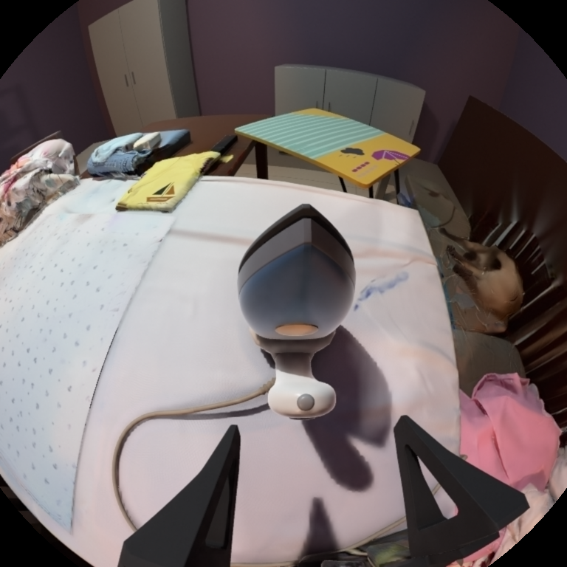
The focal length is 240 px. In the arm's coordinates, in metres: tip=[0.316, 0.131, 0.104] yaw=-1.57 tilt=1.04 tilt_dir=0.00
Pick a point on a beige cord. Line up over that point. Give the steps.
Beige cord: at (263, 390)
Where the gripper would land: (302, 430)
Error right in the picture ≈ -0.035 m
Error up in the picture ≈ 0.037 m
Picture right, in the arm's axes = (cos(yaw), sin(yaw)) = (cos(-1.57), sin(-1.57)) = (0.001, -1.000)
Picture up, in the arm's axes = (-sin(yaw), cos(yaw)) = (1.000, 0.001)
Move = error right × picture right + error up × picture up = -0.035 × (0.001, -1.000) + 0.037 × (1.000, 0.001) = (0.037, 0.035) m
Goal = tip + move = (0.316, 0.131) + (0.037, 0.035) = (0.353, 0.166) m
Distance to move = √(0.037² + 0.035²) = 0.051 m
Lined up before the move (within 0.02 m)? 0.051 ≥ 0.02, so no
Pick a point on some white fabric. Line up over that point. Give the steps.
White fabric: at (59, 314)
Where the gripper would land: (302, 430)
Error right in the picture ≈ -0.363 m
Error up in the picture ≈ 0.107 m
Picture right, in the arm's axes = (cos(yaw), sin(yaw)) = (cos(-1.57), sin(-1.57)) = (0.001, -1.000)
Picture up, in the arm's axes = (-sin(yaw), cos(yaw)) = (1.000, 0.001)
Move = error right × picture right + error up × picture up = -0.363 × (0.001, -1.000) + 0.107 × (1.000, 0.001) = (0.107, 0.363) m
Goal = tip + move = (0.316, 0.131) + (0.107, 0.363) = (0.423, 0.494) m
Distance to move = √(0.107² + 0.363²) = 0.378 m
Lined up before the move (within 0.02 m)? 0.378 ≥ 0.02, so no
